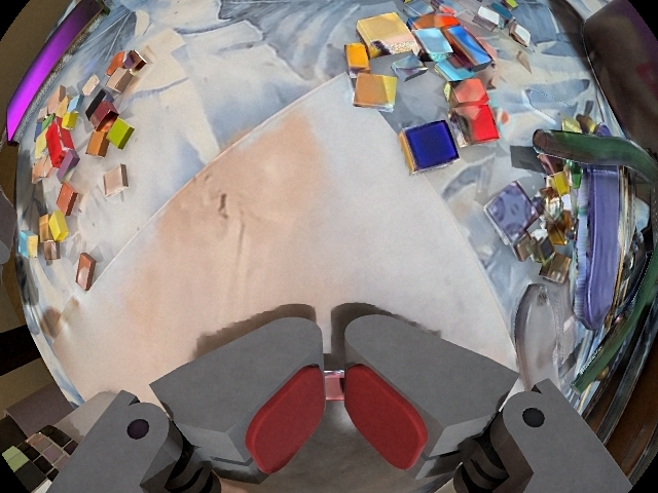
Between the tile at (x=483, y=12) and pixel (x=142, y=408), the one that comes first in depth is pixel (x=142, y=408).
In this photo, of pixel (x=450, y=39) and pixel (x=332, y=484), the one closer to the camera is pixel (x=450, y=39).
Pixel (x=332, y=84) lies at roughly eleven centimetres from the camera.
